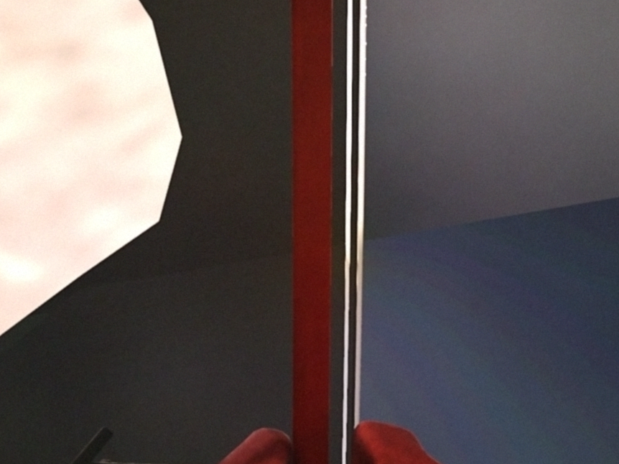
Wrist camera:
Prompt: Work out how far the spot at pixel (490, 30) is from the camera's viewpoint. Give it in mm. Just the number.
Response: 1659

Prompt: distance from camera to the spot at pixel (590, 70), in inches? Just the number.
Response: 63.8

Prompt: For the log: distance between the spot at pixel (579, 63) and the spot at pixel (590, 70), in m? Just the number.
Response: 0.039

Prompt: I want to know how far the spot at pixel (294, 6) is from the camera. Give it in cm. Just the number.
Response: 7.0

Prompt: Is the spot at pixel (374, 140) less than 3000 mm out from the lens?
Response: yes

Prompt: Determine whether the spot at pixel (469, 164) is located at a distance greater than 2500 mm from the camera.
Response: no

